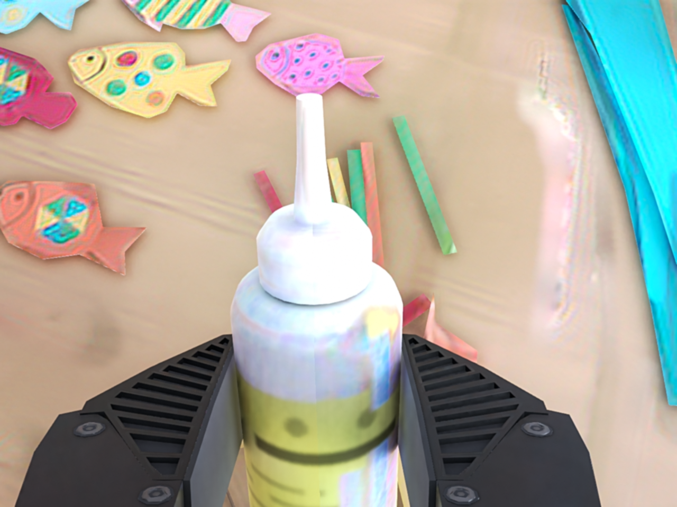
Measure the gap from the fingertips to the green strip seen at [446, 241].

roughly 125 mm

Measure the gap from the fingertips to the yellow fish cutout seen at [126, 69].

roughly 205 mm

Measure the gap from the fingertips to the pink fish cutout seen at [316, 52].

roughly 196 mm

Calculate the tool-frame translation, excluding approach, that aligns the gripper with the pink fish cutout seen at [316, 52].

5 mm to the left / 82 mm up

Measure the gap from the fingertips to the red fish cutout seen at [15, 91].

roughly 218 mm

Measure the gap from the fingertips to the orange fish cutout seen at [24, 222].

roughly 167 mm

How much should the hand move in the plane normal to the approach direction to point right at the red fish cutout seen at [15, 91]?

135 mm to the left / 65 mm up

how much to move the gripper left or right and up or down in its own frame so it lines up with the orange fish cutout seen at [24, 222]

119 mm to the left / 17 mm up

